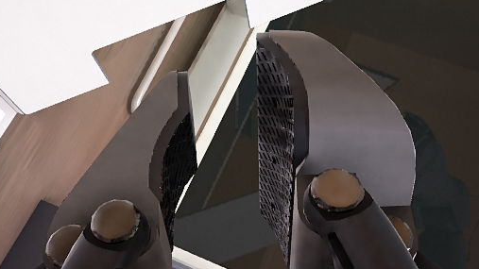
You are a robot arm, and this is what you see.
How far must the jaws travel forward to reach the level of point (216, 229)? Around 14.2 centimetres to go.
